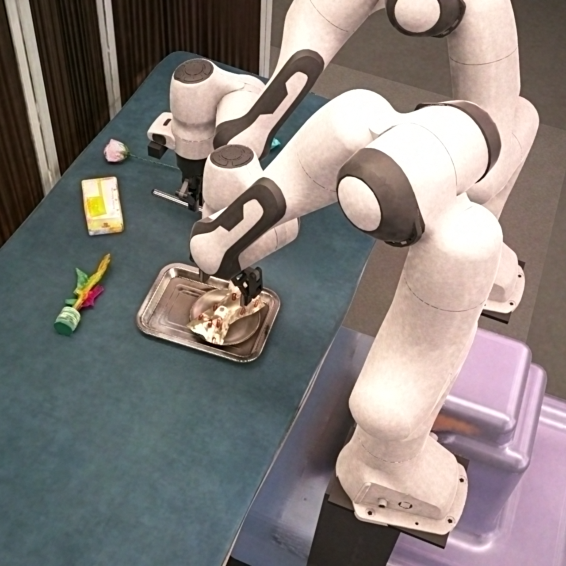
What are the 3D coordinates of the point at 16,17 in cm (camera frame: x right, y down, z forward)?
(-51.5, -51.4, 166.5)

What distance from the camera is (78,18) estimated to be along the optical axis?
2013 millimetres

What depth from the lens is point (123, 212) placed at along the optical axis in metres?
1.817

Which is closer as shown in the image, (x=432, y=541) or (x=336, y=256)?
(x=432, y=541)

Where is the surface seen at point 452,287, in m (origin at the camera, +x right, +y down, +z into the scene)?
(0.198, 0.005, 1.005)

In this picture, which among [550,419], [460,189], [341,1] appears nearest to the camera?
[460,189]

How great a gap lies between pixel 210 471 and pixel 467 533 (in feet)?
2.078

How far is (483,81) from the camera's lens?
1.383 meters

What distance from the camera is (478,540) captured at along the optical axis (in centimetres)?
178.0

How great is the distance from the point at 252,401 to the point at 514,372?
1.596 ft

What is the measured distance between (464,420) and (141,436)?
0.574 m

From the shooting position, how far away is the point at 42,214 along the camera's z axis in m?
1.796

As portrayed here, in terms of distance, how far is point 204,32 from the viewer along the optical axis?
8.304 ft

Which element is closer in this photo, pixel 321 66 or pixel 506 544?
pixel 321 66

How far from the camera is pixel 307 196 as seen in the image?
3.690 feet

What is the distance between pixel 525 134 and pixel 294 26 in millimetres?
446

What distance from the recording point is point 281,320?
1.669 m

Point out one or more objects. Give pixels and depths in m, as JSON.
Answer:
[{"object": "pink rose", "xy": [113, 151], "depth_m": 1.877}, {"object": "colourful feather shuttlecock", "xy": [65, 323], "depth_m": 1.580}, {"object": "yellow packet", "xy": [107, 207], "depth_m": 1.795}]
